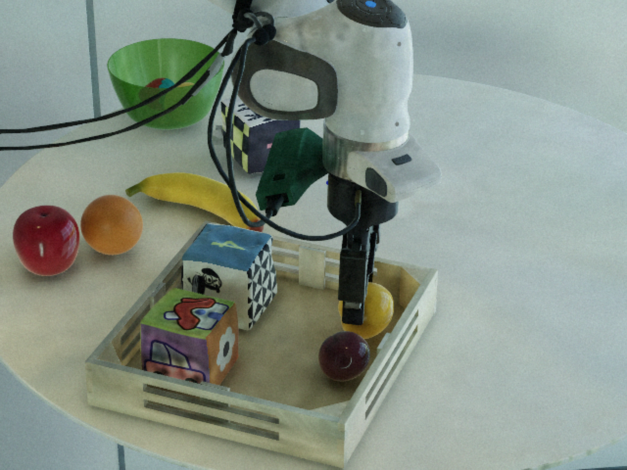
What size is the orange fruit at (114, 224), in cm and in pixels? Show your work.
Real span ≈ 7.2 cm
Edges: (80, 224), (142, 224)
Span in the image = 142 − 80 = 62 px
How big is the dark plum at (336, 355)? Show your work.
Real span ≈ 5.3 cm
Edges: (318, 355), (370, 355)
Span in the image = 370 − 318 = 52 px
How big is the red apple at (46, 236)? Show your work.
Real span ≈ 8.0 cm
Edges: (46, 205), (46, 275)
Span in the image = 275 − 205 = 70 px
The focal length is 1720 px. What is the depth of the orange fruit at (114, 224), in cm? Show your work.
Distance from the camera = focal length × real span ÷ span in the image = 1720 × 7.2 ÷ 62 = 199.7 cm
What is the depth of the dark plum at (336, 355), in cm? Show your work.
Distance from the camera = focal length × real span ÷ span in the image = 1720 × 5.3 ÷ 52 = 175.3 cm
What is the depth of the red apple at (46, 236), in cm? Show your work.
Distance from the camera = focal length × real span ÷ span in the image = 1720 × 8.0 ÷ 70 = 196.6 cm
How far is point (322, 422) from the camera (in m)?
1.665
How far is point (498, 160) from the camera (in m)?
2.224
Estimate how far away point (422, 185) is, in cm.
170.5
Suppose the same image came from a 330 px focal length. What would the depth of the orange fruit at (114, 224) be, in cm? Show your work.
Distance from the camera = focal length × real span ÷ span in the image = 330 × 7.2 ÷ 62 = 38.3 cm
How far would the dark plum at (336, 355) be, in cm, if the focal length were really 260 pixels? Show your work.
Distance from the camera = focal length × real span ÷ span in the image = 260 × 5.3 ÷ 52 = 26.5 cm
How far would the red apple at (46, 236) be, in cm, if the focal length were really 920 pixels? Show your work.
Distance from the camera = focal length × real span ÷ span in the image = 920 × 8.0 ÷ 70 = 105.1 cm
